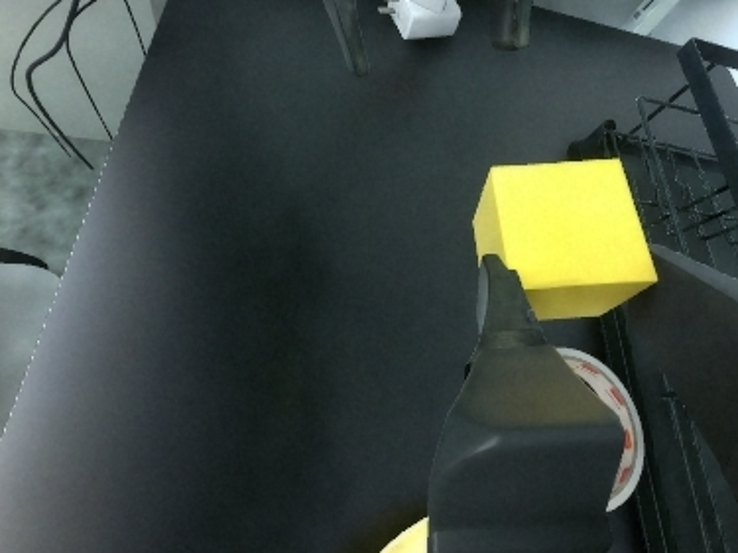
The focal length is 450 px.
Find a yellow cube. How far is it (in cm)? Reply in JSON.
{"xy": [595, 245], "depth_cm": 10.9}
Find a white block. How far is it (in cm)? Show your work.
Position in the image: (404, 18)
Opposite edges: (388, 5), (458, 25)
Apparent span = √((458 − 388)² + (25 − 5)²) = 73 px
Actual span ≈ 6.7 cm
Distance from the camera = focal length × actual span / apparent span = 450 × 6.7 / 73 = 41.3 cm
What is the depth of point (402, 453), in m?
0.256
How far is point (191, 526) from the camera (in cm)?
21.7
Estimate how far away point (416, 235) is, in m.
0.323
